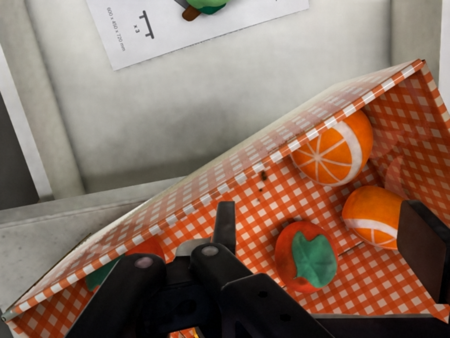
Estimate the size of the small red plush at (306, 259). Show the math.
Actual span ≈ 5.2 cm
Endpoints: (306, 221), (306, 292)
Apparent span = 292 - 221 = 71 px
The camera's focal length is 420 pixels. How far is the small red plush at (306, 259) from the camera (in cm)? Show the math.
Distance = focal length × actual span / apparent span = 420 × 5.2 / 71 = 30.8 cm
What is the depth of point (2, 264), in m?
0.33
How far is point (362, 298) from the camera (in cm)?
31.8
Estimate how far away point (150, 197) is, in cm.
32.2
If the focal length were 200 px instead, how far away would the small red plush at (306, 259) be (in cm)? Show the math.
Distance = focal length × actual span / apparent span = 200 × 5.2 / 71 = 14.6 cm
